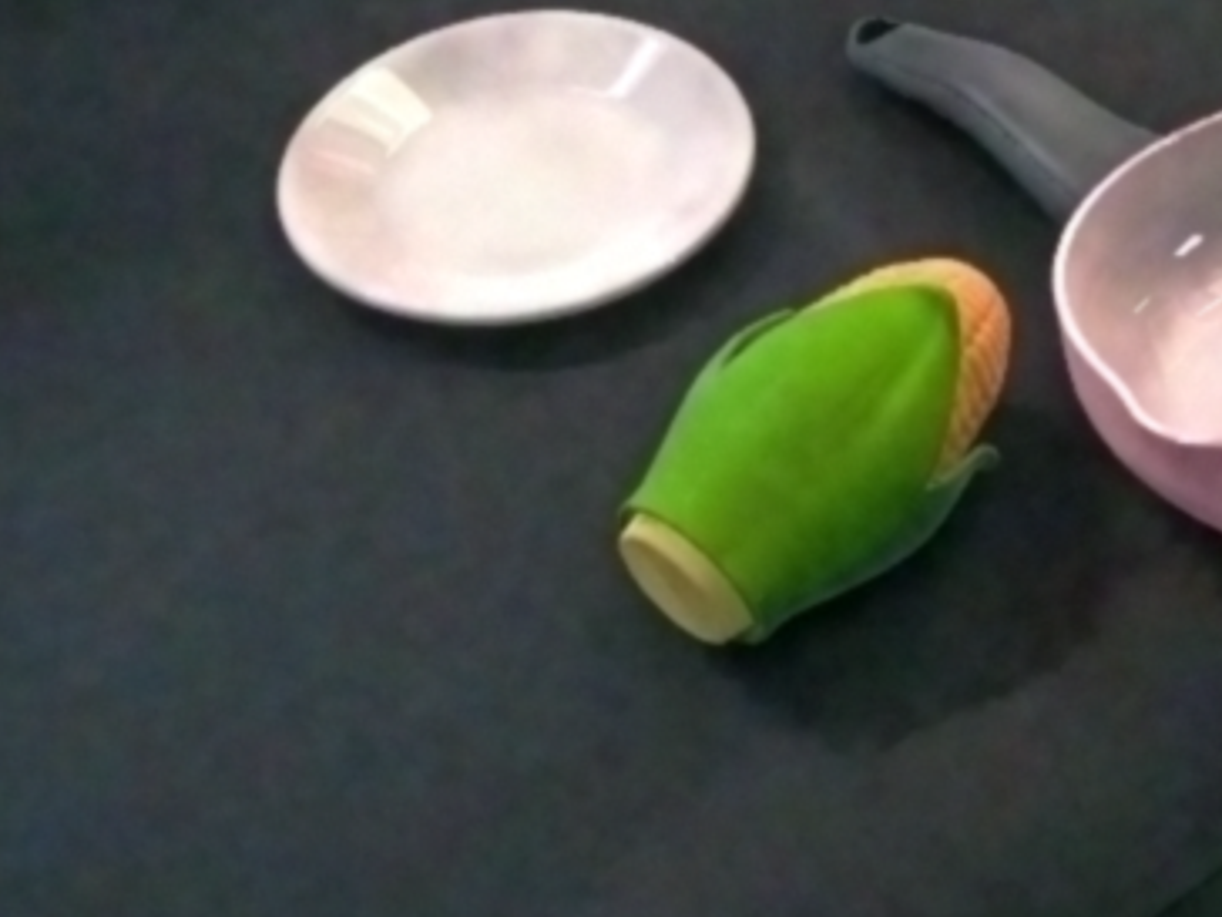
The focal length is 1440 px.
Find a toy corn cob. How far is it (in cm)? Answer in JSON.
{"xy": [847, 488], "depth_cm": 20.9}
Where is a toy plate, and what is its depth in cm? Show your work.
Position in the image: (491, 176)
Opposite edges: (278, 167), (752, 167)
Size in the image = 752 - 278 = 474 px
Physical size ≈ 9.8 cm
Depth = focal length × physical size / size in the image = 1440 × 9.8 / 474 = 29.8 cm
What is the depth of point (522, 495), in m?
0.255
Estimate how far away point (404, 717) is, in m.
0.227
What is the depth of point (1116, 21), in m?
0.341
